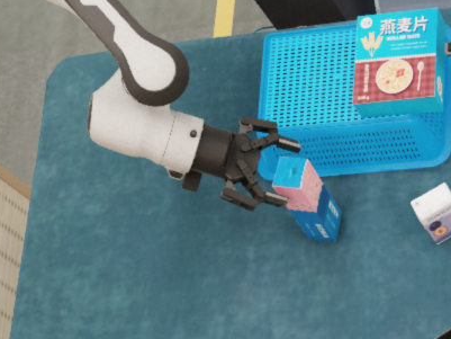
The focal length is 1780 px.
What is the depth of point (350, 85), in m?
2.961
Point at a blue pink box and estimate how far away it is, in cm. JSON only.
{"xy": [318, 202], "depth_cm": 286.3}
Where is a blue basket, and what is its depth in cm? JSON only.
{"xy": [441, 148], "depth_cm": 295.9}
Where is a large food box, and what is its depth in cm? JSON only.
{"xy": [405, 76], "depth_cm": 286.7}
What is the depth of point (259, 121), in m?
2.830
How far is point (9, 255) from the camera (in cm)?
365.8
